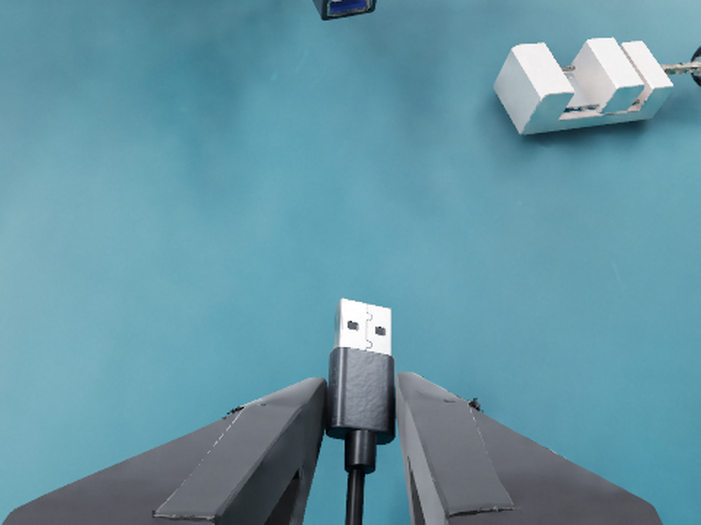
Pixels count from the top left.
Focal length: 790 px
camera to the surface at x=425, y=69 distance pls 30.0 centimetres
The black usb plug located at x=354, y=374 or the white block clamp located at x=581, y=85: which one is nearer the camera? the black usb plug
How far away does the thin dark cable located at x=351, y=515 sit from the point where this was shot? 15.1 centimetres
what is distance of the surface at x=66, y=312 to the camera 21.4 centimetres
Between the surface at x=538, y=133 and the surface at x=28, y=381, what's closest to the camera? the surface at x=28, y=381
